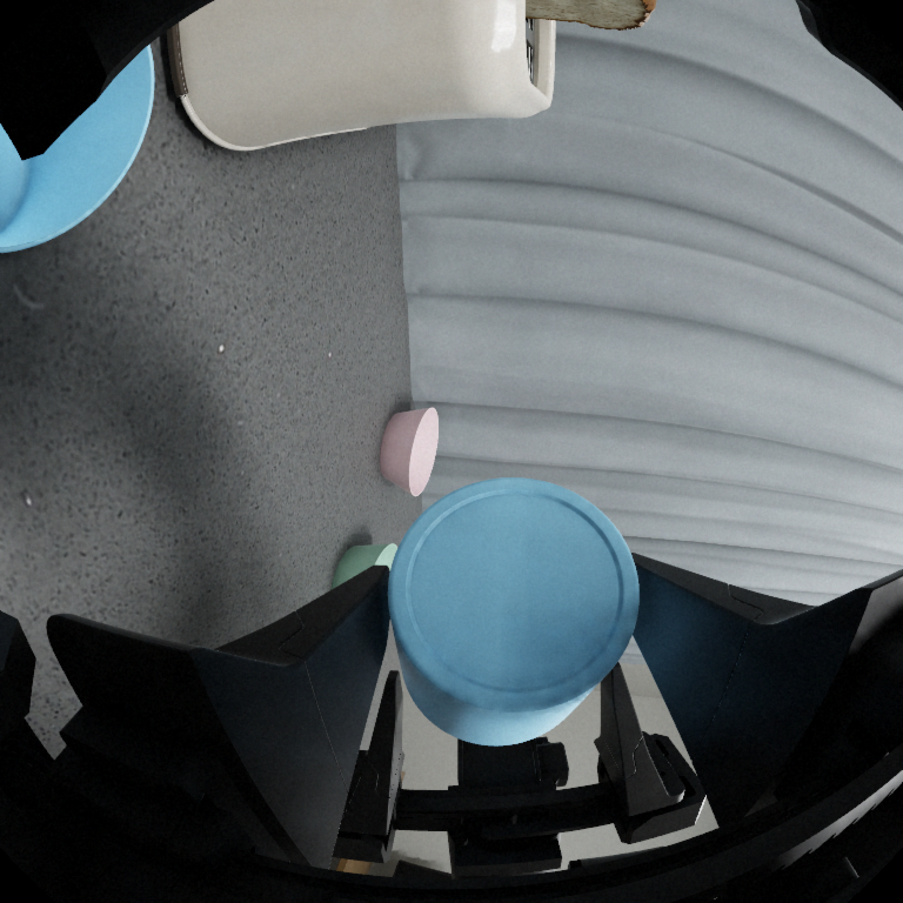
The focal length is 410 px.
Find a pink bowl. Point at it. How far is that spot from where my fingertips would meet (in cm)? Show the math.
Where the fingertips would meet: at (498, 581), depth ≈ 10.4 cm
Pink bowl: at (415, 454), depth ≈ 57.8 cm
Ahead = object depth - fingertip depth = 57.8 - 10.4 = 47.4 cm
Right of the fingertips ≈ -6.3 cm
Down from the fingertips ≈ -3.0 cm
Total distance = √(ahead² + right² + down²) = √(47.4² + (-6.3)² + (-3.0)²) = 47.9 cm
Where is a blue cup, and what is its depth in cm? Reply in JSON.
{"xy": [500, 649], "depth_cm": 7.6}
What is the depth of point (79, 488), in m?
0.132
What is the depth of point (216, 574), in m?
0.238
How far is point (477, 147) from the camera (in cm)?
33.9
